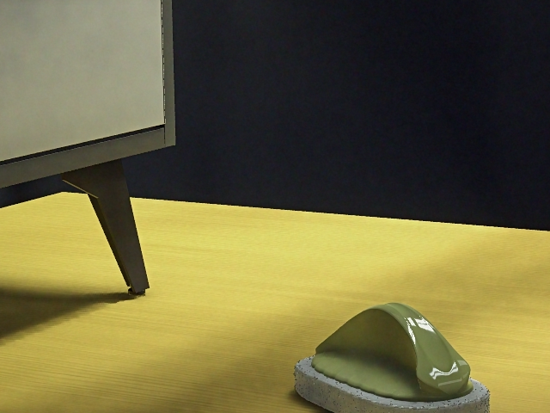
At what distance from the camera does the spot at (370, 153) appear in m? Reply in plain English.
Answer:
The depth is 2.15 meters.
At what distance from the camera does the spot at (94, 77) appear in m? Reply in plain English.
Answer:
The depth is 1.29 meters.
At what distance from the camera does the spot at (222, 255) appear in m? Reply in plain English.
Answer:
The depth is 1.56 meters.
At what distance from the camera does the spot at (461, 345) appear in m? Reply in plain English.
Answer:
The depth is 1.23 meters.
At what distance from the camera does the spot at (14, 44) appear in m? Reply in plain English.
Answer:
The depth is 1.20 meters.
